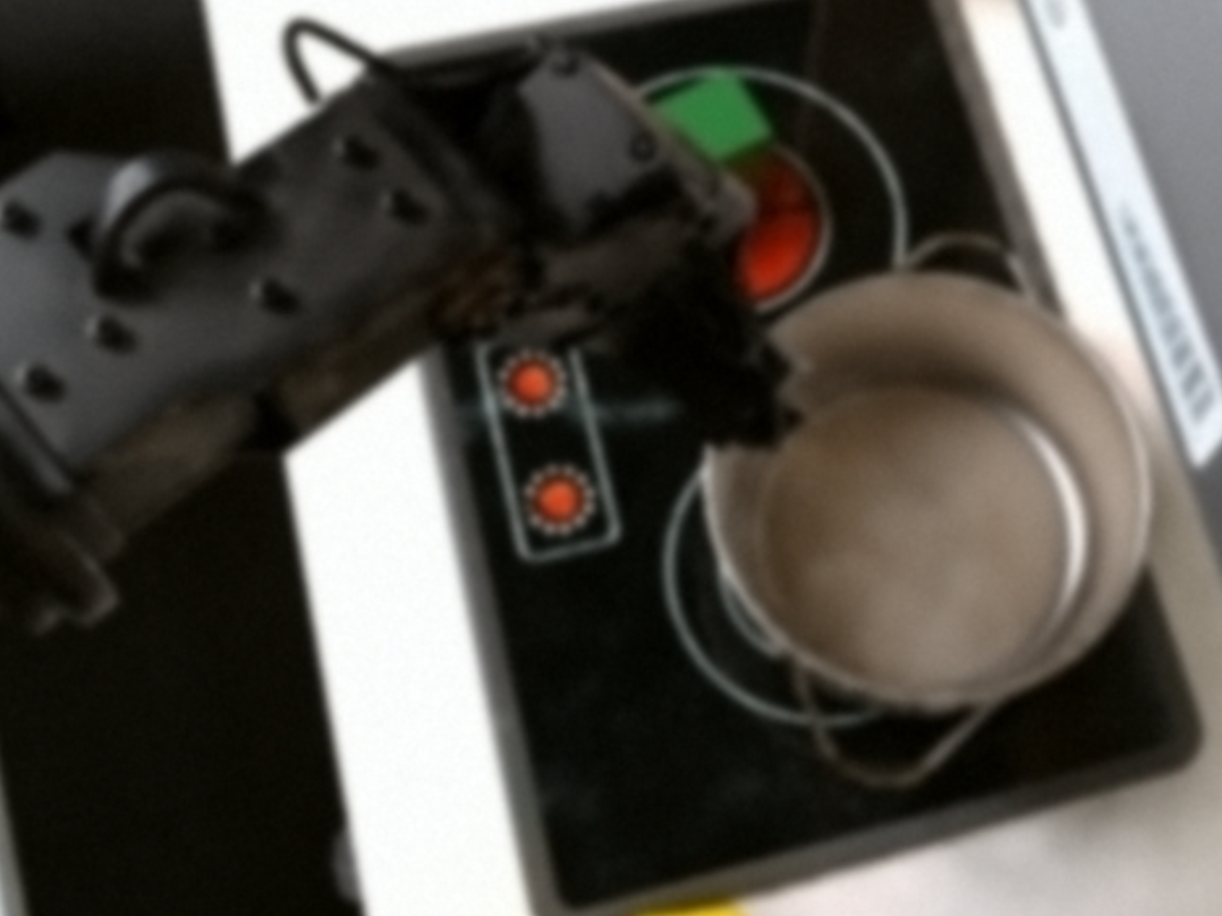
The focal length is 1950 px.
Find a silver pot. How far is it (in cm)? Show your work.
Position in the image: (987, 561)
Opposite edges: (820, 296), (1036, 683)
Size in pixels = √((1036 − 820)² + (683 − 296)²) = 443 px
Physical size ≈ 12.1 cm
Distance from the camera = focal length × physical size ÷ size in pixels = 1950 × 12.1 ÷ 443 = 53.3 cm
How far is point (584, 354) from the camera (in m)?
0.583
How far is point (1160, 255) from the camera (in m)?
0.305
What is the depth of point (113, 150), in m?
1.202
